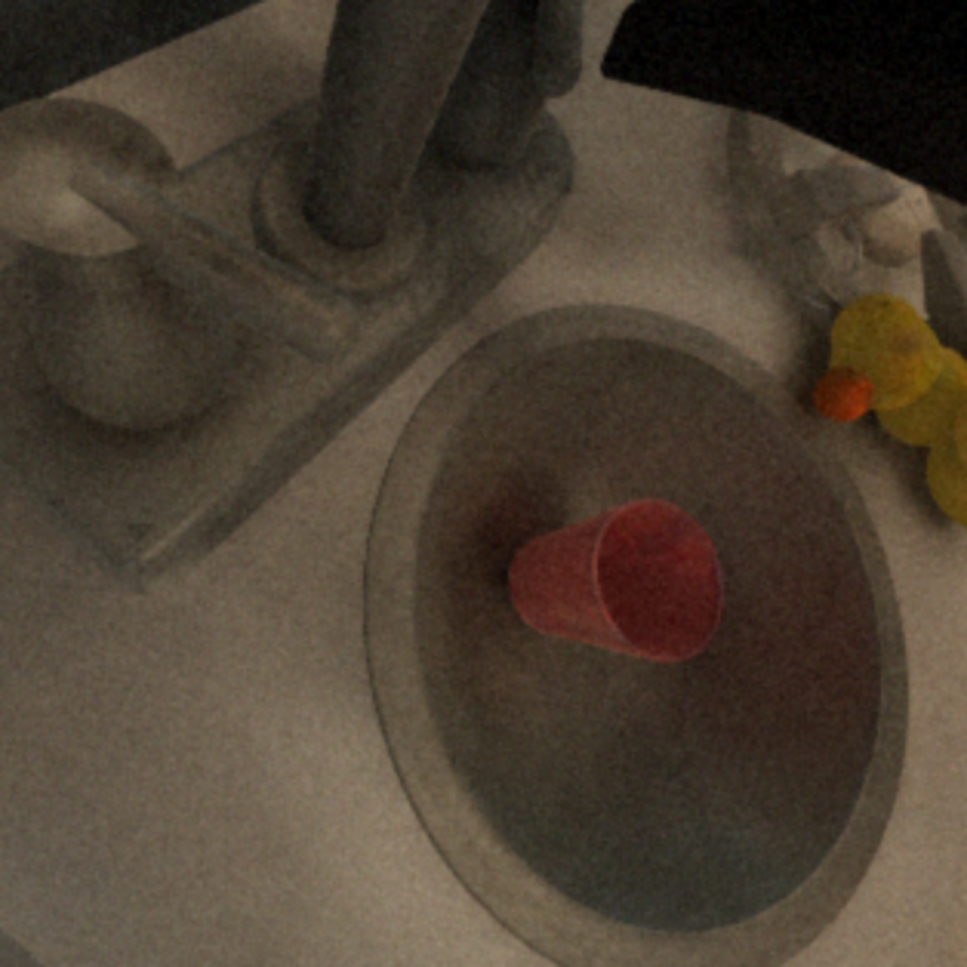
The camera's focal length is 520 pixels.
**Give me the range from the camera to the spout @ <377, 75>.
(1) 5.9in (2) 1.3in (3) 2.8in**
(3)

**Width of the red cup greater than 3in?
(1) No (2) Yes**
(1)

**Between the tap handle @ <124, 257> and the sink bowl, which is further from where the shot was taken?
(1) the sink bowl (2) the tap handle**
(1)

